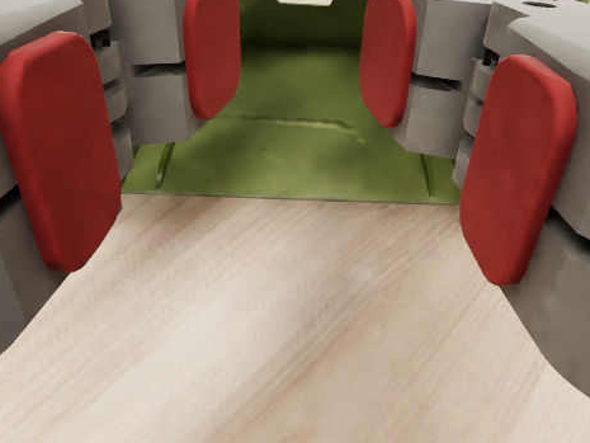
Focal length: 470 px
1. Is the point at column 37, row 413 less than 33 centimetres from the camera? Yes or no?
Yes.
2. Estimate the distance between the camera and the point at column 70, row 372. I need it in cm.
Roughly 14 centimetres.
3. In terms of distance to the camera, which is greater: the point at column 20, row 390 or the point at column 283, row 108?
The point at column 283, row 108.
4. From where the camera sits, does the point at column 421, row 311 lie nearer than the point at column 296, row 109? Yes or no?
Yes.
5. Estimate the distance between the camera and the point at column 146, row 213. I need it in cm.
Roughly 18 centimetres.
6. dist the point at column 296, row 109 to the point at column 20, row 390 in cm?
Roughly 15 centimetres.
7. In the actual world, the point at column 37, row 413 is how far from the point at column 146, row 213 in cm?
Roughly 7 centimetres.
